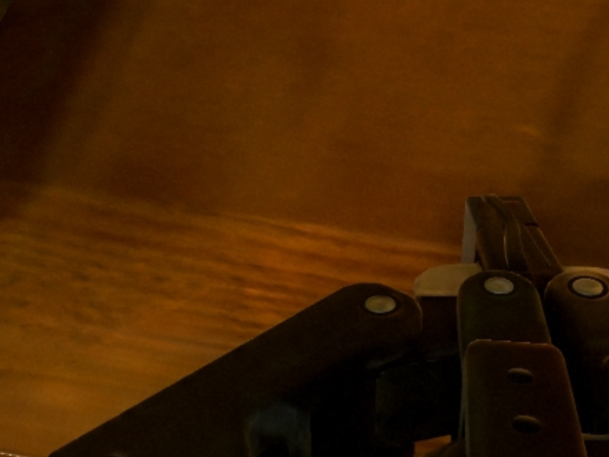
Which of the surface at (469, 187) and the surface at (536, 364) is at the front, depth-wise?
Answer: the surface at (536, 364)
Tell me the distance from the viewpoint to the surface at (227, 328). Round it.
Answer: roughly 17 cm
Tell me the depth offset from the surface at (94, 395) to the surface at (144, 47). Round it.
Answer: roughly 5 cm
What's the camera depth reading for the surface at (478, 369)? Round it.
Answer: roughly 10 cm
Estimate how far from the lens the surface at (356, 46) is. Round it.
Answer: roughly 22 cm
